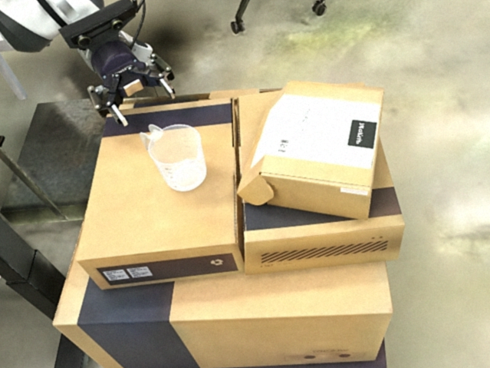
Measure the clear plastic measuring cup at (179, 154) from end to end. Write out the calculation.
True span: about 10.5 cm
Opposite edges: (164, 128), (198, 185)
Span in the image = sqrt((198 - 164)^2 + (185 - 128)^2) = 66 px
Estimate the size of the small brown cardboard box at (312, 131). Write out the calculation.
True span: about 21.4 cm
Opposite edges: (302, 209), (319, 82)
Span in the image = sqrt((319 - 302)^2 + (209 - 82)^2) = 128 px
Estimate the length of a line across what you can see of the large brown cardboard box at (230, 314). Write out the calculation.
True span: about 55.2 cm
Opposite edges: (62, 289), (383, 337)
Span in the image = sqrt((383 - 62)^2 + (337 - 289)^2) = 325 px
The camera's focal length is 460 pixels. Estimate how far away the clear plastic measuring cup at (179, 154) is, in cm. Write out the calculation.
Depth = focal length * true span / span in the image = 460 * 10.5 / 66 = 73.2 cm
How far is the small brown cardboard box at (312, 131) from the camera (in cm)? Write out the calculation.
Depth = focal length * true span / span in the image = 460 * 21.4 / 128 = 76.9 cm
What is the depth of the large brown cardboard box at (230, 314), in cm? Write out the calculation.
Depth = focal length * true span / span in the image = 460 * 55.2 / 325 = 78.1 cm
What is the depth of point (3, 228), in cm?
93.7
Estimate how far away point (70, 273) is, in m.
0.80
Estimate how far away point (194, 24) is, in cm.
221.9
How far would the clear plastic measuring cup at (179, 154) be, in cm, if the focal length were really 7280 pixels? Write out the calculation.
Depth = focal length * true span / span in the image = 7280 * 10.5 / 66 = 1158.2 cm
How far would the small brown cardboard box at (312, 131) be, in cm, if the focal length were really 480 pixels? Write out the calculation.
Depth = focal length * true span / span in the image = 480 * 21.4 / 128 = 80.2 cm
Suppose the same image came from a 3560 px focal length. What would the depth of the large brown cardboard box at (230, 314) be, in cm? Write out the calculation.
Depth = focal length * true span / span in the image = 3560 * 55.2 / 325 = 604.7 cm
